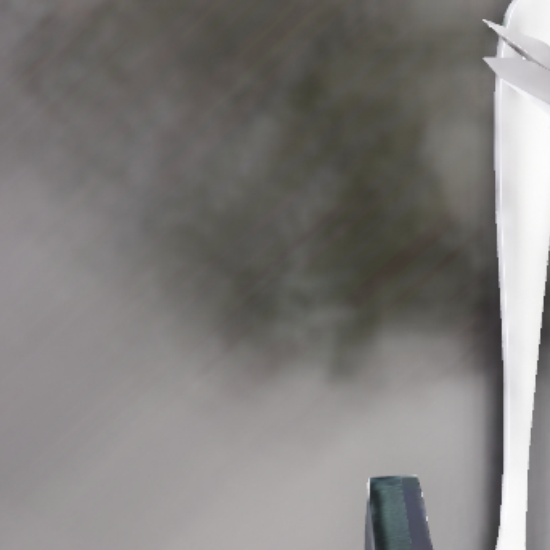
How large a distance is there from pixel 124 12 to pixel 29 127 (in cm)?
2.7

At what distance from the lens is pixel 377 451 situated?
220 millimetres

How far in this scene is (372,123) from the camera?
20.8 centimetres

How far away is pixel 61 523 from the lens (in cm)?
22.4

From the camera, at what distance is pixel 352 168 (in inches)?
8.25

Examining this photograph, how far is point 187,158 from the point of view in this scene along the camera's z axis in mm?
210

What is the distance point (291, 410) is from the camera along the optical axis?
0.718 feet

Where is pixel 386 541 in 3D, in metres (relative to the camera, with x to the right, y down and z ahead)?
(0.015, 0.035, 0.143)

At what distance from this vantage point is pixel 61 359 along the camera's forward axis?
21.8 centimetres

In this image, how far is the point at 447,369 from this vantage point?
0.217m

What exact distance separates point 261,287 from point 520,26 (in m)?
0.067

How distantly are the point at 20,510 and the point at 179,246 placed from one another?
63mm

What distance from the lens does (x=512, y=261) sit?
0.206 meters

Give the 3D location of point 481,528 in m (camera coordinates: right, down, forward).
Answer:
(0.043, 0.052, 0.223)

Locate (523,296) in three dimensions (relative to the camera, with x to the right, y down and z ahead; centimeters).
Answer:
(4.7, 0.4, 20.7)
